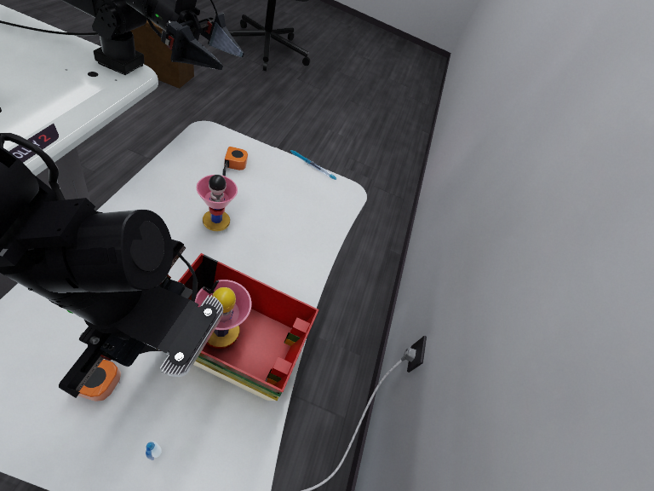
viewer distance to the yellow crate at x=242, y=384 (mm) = 448
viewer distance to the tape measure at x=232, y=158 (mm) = 750
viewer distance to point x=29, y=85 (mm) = 630
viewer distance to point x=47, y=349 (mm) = 470
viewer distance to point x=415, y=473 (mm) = 721
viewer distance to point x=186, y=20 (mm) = 628
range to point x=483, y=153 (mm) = 1174
